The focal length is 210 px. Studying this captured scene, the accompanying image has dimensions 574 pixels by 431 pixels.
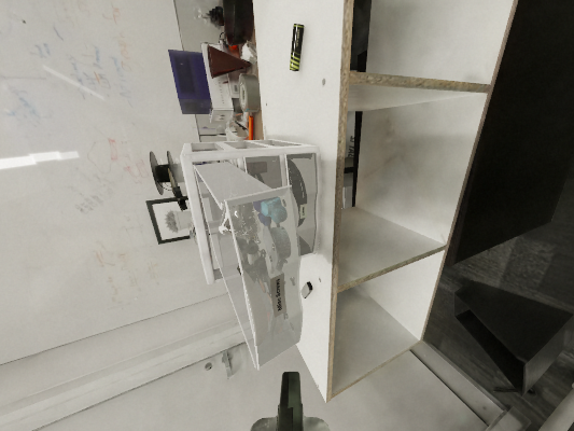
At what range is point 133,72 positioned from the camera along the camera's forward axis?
39.22 inches

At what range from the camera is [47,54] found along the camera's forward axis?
34.88 inches

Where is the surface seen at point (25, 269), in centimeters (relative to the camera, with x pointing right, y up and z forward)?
(-127.6, -26.7, 107.6)

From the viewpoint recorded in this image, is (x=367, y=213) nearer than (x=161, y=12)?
Yes

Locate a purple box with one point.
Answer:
[182,65]

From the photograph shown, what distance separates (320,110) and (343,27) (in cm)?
8.3

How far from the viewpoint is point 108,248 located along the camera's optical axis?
1180mm

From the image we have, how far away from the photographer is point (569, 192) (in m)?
0.590

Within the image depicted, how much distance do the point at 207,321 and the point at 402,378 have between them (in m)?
1.154

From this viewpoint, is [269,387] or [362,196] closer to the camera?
[362,196]

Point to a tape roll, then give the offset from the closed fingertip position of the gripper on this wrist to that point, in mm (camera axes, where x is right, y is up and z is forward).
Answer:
(248, 102), offset (-125, 476, 566)

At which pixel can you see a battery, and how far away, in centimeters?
[293,63], 28.7 centimeters

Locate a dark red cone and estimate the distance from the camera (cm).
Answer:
(221, 61), 67.0 cm

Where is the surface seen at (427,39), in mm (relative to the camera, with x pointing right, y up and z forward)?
(281, 349, 400)

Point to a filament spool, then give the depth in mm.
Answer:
(157, 176), 951 mm

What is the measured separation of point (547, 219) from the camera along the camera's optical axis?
0.614 m

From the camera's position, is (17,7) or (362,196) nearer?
(362,196)

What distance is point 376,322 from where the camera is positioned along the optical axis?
610 mm

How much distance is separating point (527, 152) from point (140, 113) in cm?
144.6

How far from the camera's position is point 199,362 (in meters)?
1.223

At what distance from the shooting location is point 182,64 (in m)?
0.721

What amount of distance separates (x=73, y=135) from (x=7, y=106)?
0.673 feet
